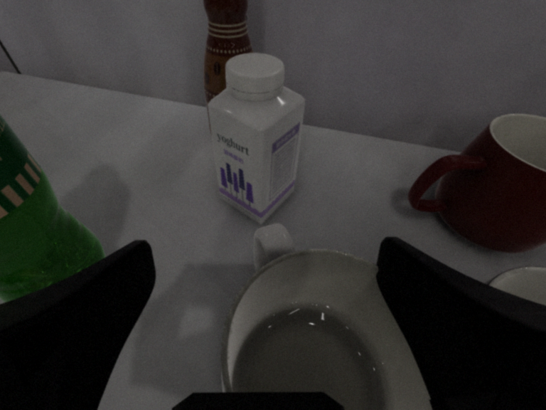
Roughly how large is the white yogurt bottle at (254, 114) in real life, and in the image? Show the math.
Real span ≈ 12.7 cm
Edge pixels: (243, 212), (262, 53)
Span in the image = √((262 − 243)² + (212 − 53)²) = 160 px
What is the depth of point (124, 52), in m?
0.36
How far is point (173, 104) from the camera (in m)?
0.38
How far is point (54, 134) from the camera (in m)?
0.33
